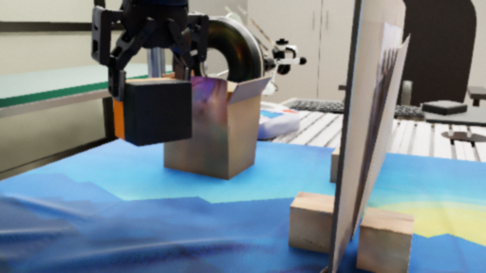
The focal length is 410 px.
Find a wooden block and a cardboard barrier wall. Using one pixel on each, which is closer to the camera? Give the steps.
Wooden block: pixel (397, 227), depth ≈ 40.5 cm
Cardboard barrier wall: pixel (381, 24), depth ≈ 44.7 cm
Depths: 40.5 < 44.7
Answer: wooden block
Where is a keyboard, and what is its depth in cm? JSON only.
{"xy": [319, 105], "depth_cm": 127.1}
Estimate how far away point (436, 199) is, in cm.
59.0
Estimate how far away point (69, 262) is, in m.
0.42
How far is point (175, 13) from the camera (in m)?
0.48
